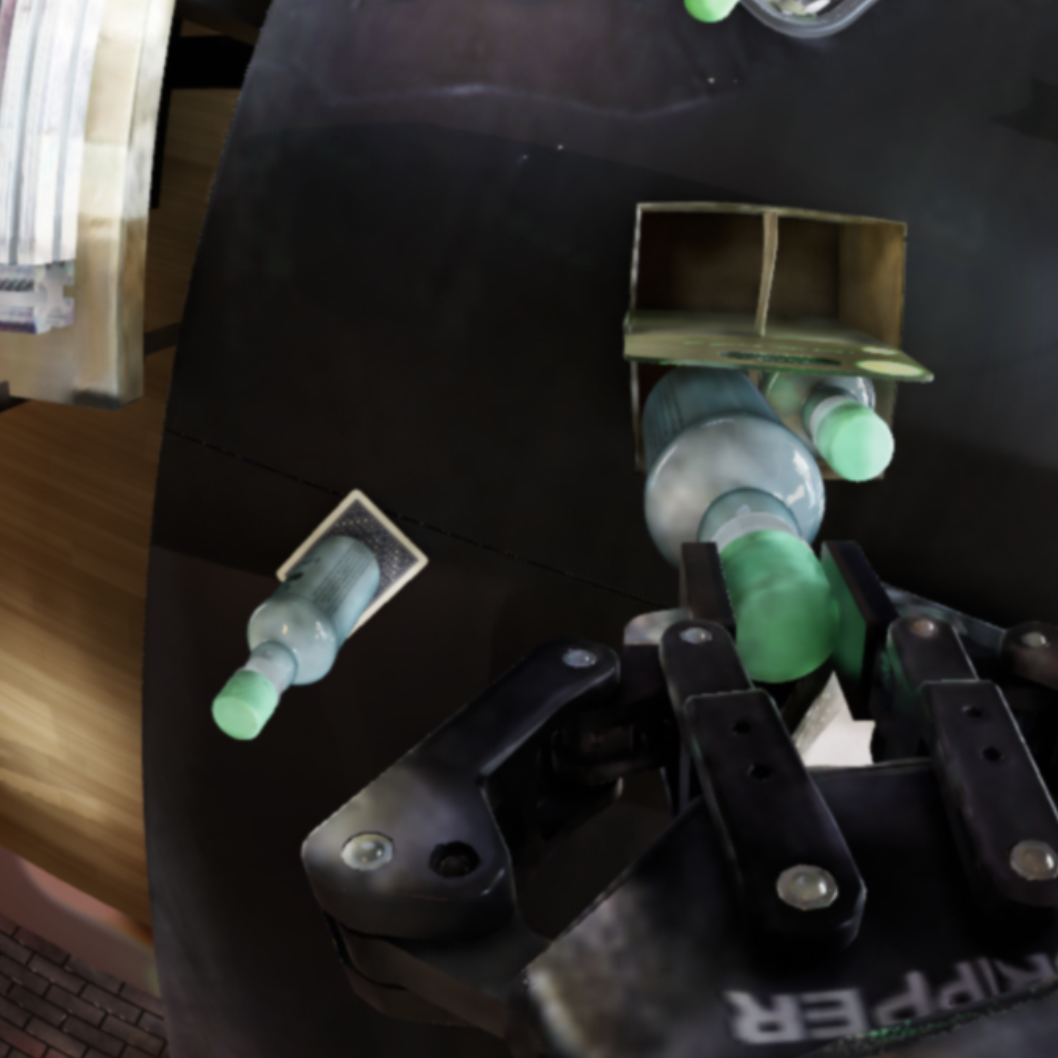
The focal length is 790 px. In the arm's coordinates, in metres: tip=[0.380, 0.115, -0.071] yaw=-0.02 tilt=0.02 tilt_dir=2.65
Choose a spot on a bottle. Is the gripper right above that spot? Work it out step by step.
Bottle: pixel (729, 469)
Going straight down, the gripper lands at: (756, 554)
Error right in the picture: about -0.005 m
Error up in the picture: about 0.014 m
Picture right, in the arm's axes = (cos(yaw), sin(yaw)) = (cos(-0.02), sin(-0.02)) = (1.000, -0.020)
Picture up, in the arm's axes = (-sin(yaw), cos(yaw)) = (0.020, 1.000)
Move = error right * picture right + error up * picture up = -0.005 * (1.000, -0.020) + 0.014 * (0.020, 1.000) = (-0.005, 0.014) m
Target = tip + move = (0.380, 0.115) + (-0.005, 0.014) = (0.375, 0.129) m
Length of the move = sqrt((-0.005)^2 + 0.014^2) = 0.015 m
Lined up (within 0.02 m)? 0.015 < 0.02, so yes
